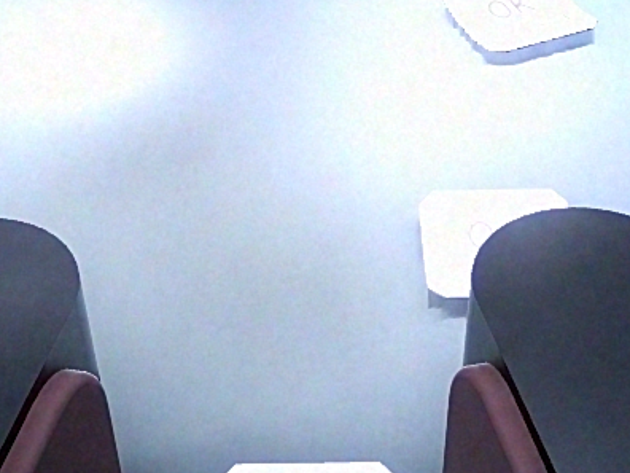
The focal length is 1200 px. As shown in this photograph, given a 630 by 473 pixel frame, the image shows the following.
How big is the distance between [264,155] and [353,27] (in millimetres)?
37

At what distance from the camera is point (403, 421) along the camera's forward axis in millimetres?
146

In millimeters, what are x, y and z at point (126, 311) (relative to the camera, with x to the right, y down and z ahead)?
(-25, 10, 160)

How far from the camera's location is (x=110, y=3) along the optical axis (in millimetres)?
214

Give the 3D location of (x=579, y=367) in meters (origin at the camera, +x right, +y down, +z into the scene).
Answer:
(0.021, 0.011, 0.098)

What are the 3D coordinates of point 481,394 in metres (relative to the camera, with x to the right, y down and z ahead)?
(0.014, 0.013, 0.098)

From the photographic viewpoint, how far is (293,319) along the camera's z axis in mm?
158

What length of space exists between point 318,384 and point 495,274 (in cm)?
4.9

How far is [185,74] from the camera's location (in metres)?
0.20

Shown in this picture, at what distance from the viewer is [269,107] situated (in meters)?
0.19

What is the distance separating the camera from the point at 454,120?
18.8 cm

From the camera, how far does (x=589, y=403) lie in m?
0.10

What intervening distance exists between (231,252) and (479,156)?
41mm

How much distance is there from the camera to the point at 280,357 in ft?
0.50

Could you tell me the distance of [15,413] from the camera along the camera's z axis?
95 millimetres

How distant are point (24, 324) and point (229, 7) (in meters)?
0.12

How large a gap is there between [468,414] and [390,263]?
64 mm
